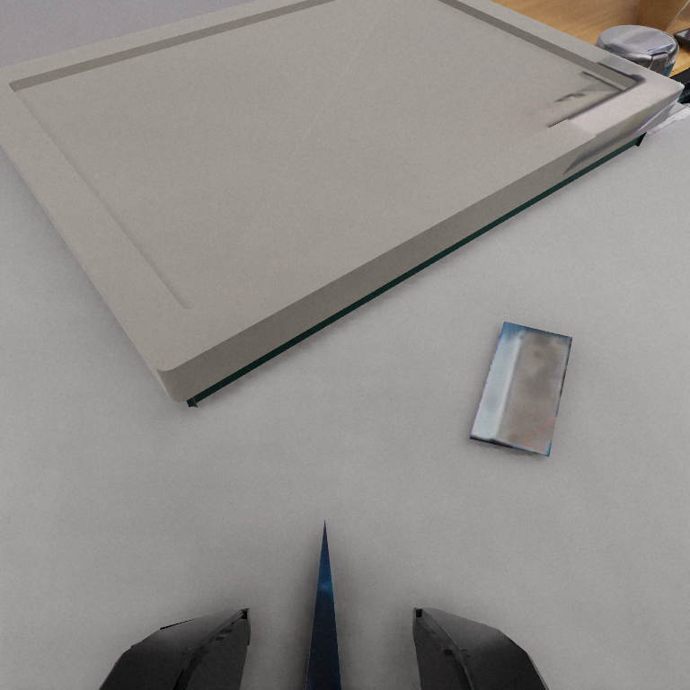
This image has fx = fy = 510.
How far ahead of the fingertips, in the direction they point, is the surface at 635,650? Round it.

1 centimetre.

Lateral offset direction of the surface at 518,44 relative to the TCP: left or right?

Right.

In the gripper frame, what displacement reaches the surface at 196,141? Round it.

You'd move 4 centimetres to the left, 10 centimetres up and 8 centimetres forward.

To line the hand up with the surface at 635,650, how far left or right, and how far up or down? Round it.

Right: 6 centimetres, down: 1 centimetre.

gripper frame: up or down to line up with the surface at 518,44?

You'd move up.

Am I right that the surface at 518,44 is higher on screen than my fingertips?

Yes.

